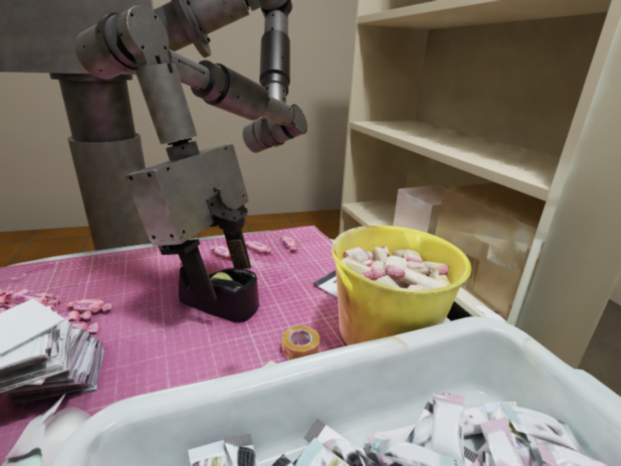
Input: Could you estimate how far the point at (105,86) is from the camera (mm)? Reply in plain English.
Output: 803 millimetres from the camera.
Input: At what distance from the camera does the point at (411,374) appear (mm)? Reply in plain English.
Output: About 357 millimetres.
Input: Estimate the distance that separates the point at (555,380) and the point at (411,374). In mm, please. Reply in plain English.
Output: About 124 millimetres.
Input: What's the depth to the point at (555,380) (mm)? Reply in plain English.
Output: 326 millimetres or so.
